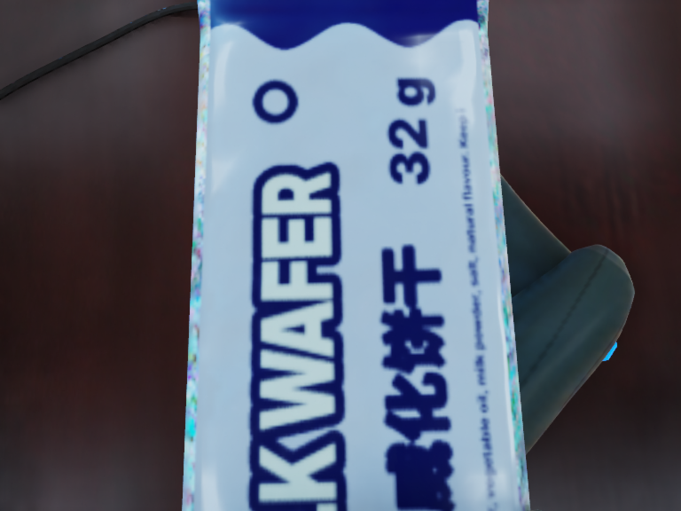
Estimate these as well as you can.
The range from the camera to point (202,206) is 115 mm.
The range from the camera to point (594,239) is 276 mm.
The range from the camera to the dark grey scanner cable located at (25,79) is 290 mm.
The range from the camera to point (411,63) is 121 mm.
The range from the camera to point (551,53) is 299 mm.
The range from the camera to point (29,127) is 289 mm.
